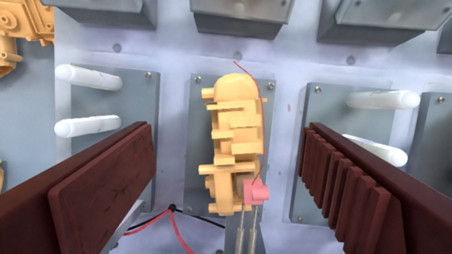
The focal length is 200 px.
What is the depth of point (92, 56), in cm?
16.8
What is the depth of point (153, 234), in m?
0.186
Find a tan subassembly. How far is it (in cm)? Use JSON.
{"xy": [228, 167], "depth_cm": 9.4}
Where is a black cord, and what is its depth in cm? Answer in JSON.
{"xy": [173, 207], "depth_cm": 17.7}
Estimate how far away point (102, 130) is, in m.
0.143
